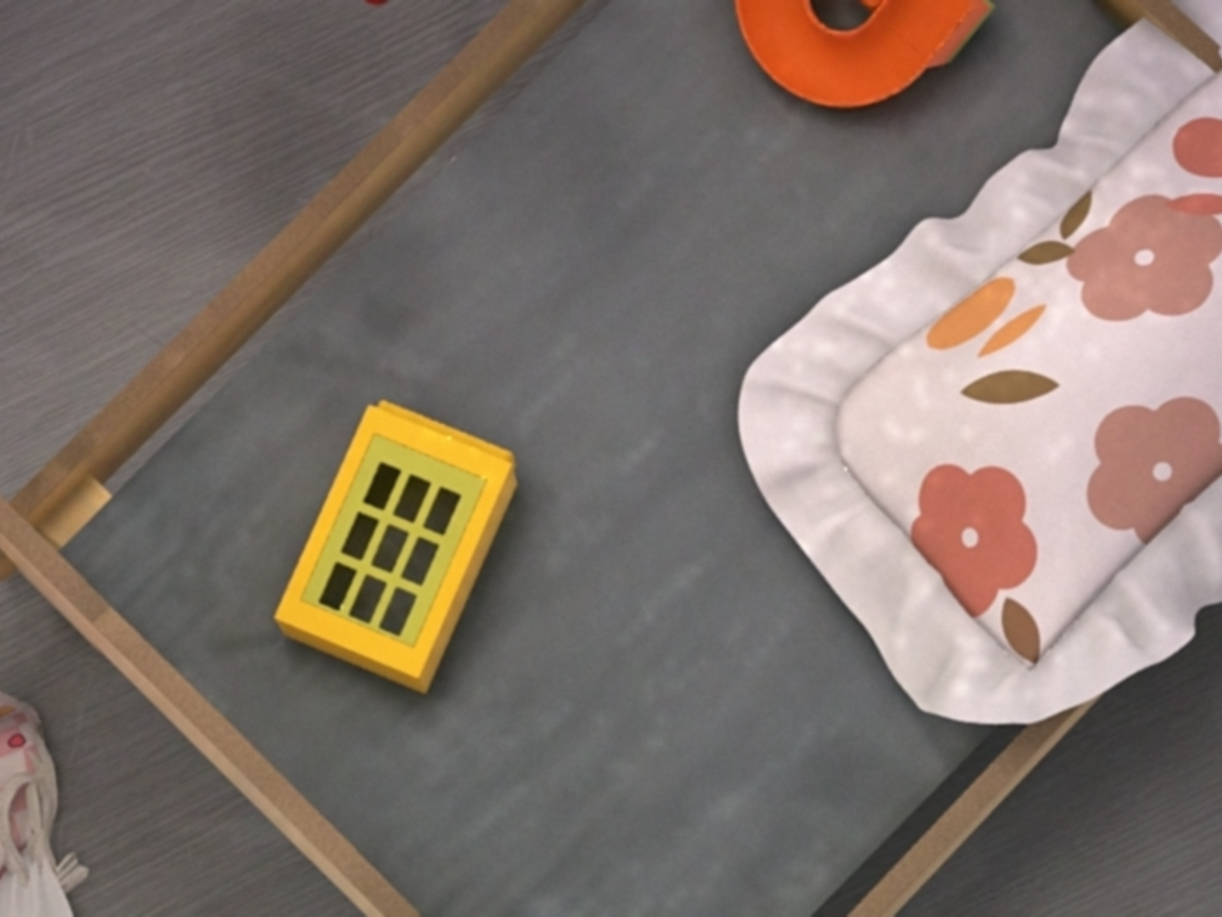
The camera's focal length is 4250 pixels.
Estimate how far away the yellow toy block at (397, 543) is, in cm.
172.3
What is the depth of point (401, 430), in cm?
171.3
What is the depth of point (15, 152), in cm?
186.3
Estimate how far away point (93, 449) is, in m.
1.729
